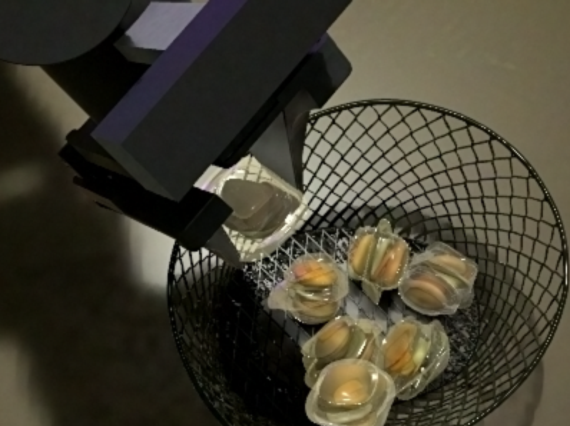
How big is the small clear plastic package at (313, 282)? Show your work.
True span ~ 4.3 cm
Opposite edges: (294, 317), (330, 255)
Span in pixels = sqrt((330 - 294)**2 + (317 - 255)**2) = 72 px
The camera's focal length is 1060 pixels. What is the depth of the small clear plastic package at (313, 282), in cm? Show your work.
Distance from the camera = focal length * true span / span in pixels = 1060 * 4.3 / 72 = 63.3 cm
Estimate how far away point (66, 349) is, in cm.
62.0
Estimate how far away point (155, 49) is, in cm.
32.9
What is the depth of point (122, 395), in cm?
61.3
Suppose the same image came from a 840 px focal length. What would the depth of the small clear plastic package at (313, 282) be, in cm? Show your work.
Distance from the camera = focal length * true span / span in pixels = 840 * 4.3 / 72 = 50.2 cm
